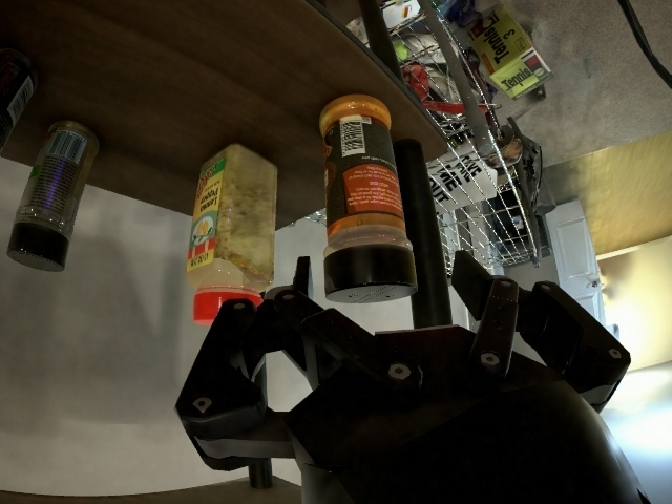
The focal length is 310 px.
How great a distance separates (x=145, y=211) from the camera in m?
0.413

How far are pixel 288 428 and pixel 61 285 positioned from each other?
416 mm

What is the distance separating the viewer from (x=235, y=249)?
21.4 centimetres

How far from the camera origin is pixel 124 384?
1.081 ft

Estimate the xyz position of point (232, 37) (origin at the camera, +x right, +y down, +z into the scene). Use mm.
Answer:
(-62, -128, 147)

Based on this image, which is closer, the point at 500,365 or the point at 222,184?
the point at 500,365

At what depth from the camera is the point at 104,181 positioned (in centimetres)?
26.7

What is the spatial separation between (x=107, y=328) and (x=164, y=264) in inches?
5.24

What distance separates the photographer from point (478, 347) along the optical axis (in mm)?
77

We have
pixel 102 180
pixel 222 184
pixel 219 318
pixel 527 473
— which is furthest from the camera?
pixel 102 180

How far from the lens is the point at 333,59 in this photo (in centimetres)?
17.2

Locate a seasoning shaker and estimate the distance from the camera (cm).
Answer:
(53, 162), 16.1 cm

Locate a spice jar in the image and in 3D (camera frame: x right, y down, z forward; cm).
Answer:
(373, 186), at (2.2, -3.8, 17.7)

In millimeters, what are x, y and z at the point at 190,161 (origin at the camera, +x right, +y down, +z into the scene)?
(-137, -85, 261)

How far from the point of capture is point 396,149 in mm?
254

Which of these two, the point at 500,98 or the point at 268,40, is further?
the point at 500,98

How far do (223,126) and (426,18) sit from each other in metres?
0.499

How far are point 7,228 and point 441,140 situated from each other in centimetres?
52.4

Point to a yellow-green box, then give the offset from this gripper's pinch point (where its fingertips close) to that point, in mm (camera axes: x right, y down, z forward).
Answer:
(500, 41), offset (625, -841, 736)

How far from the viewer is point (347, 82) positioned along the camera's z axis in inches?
7.53
